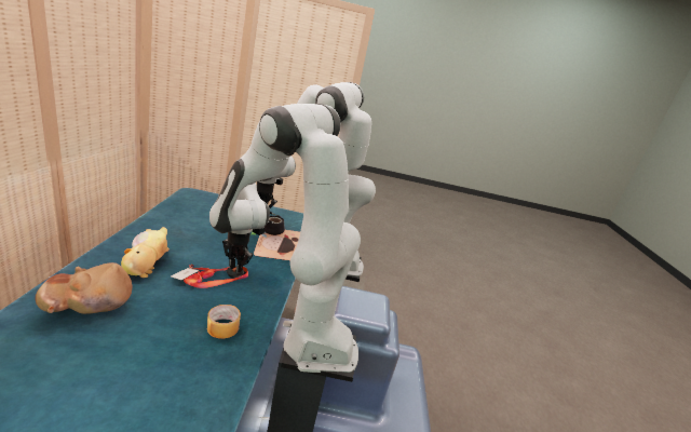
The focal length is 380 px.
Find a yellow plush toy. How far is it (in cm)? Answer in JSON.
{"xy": [144, 260], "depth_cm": 124.9}
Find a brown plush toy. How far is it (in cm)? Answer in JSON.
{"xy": [81, 289], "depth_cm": 102.3}
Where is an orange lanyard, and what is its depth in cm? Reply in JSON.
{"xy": [191, 280], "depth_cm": 128.9}
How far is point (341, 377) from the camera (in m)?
1.060
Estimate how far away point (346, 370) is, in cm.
107.0
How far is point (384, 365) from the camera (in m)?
1.284
